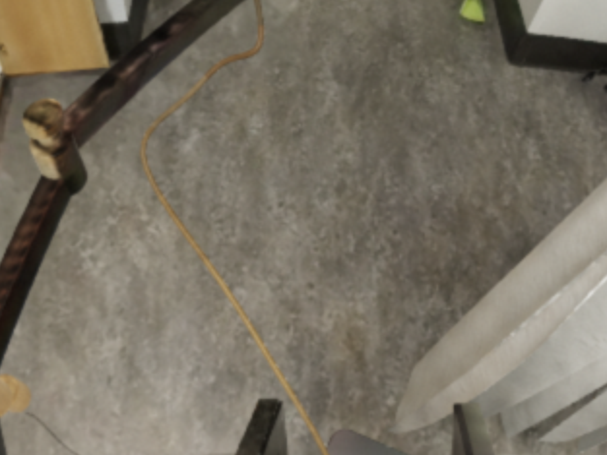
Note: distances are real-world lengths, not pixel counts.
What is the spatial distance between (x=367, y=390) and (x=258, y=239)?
47.3 cm

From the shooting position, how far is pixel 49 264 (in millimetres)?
1602

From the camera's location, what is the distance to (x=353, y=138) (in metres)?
1.817

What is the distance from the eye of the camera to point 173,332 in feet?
5.060

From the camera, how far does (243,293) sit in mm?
1596

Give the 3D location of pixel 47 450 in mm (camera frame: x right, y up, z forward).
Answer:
(-621, -505, 1397)

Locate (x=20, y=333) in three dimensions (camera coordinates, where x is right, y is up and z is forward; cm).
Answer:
(-71.9, -24.7, 151.7)

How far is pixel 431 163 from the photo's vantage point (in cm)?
179.7

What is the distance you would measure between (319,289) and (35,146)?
4.136 ft

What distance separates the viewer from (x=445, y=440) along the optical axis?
4.780ft

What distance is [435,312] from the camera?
5.251 feet

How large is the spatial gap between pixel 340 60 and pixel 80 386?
1.189 m

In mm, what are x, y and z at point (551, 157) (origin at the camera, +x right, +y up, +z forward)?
(737, 223, 1840)

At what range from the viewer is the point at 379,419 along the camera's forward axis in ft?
4.835

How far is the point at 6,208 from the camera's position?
1.667 metres
